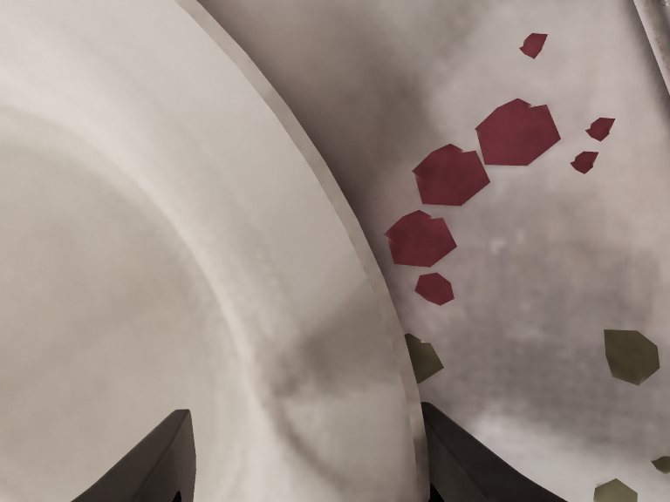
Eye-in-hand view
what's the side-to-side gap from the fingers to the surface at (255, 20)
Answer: Left by 8 mm
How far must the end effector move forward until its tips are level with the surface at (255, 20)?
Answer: 33 mm
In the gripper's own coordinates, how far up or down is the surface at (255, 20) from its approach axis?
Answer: Up by 72 mm
